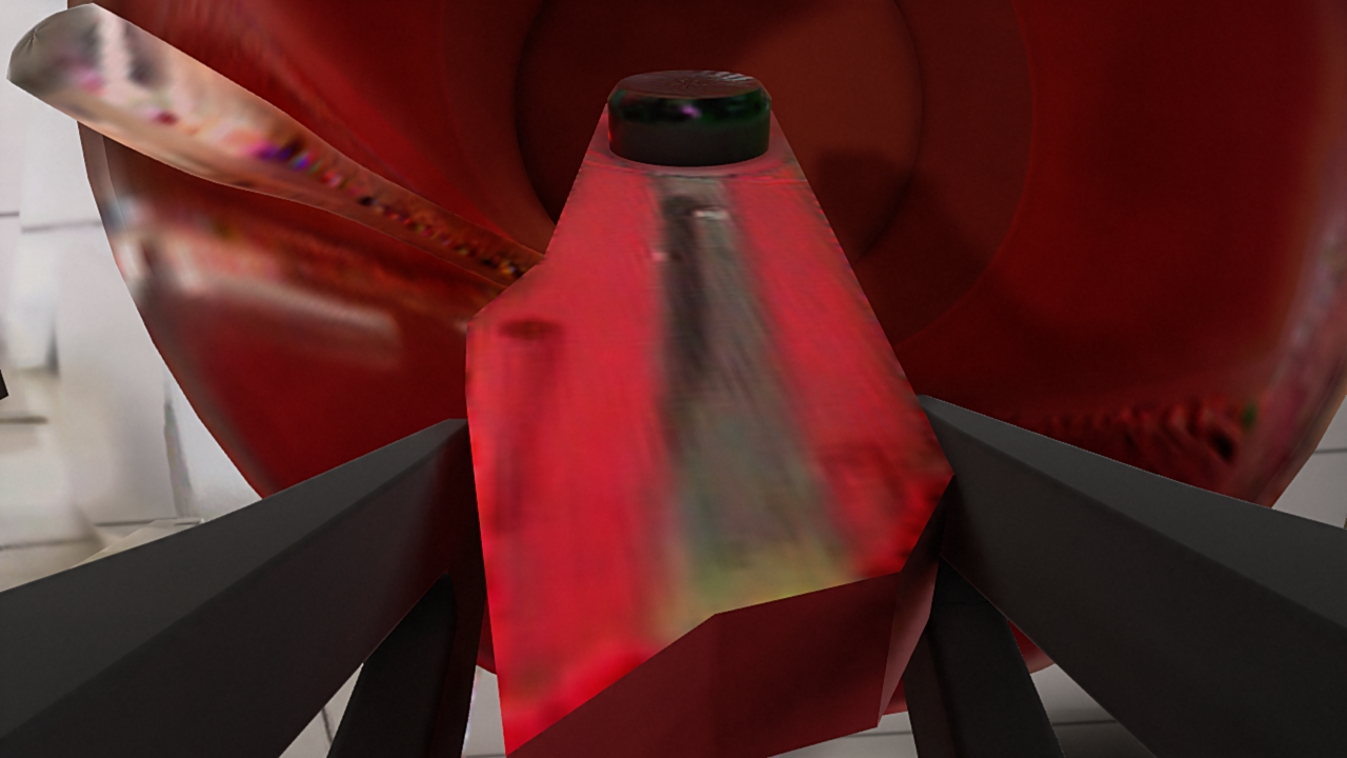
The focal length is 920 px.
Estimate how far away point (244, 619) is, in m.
0.040
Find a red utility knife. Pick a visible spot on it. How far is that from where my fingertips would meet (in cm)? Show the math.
Where the fingertips would meet: at (682, 471), depth ~ 8.4 cm
Red utility knife: at (721, 337), depth ~ 8.1 cm
Ahead = object depth - fingertip depth = 8.1 - 8.4 = -0.3 cm
Right of the fingertips ~ 0.3 cm
Down from the fingertips ~ -1.2 cm
Straight-line distance = sqrt(ahead**2 + right**2 + down**2) = sqrt((-0.3)**2 + 0.3**2 + (-1.2)**2) = 1.3 cm
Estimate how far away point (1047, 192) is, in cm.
22.5
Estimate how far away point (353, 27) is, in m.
0.182
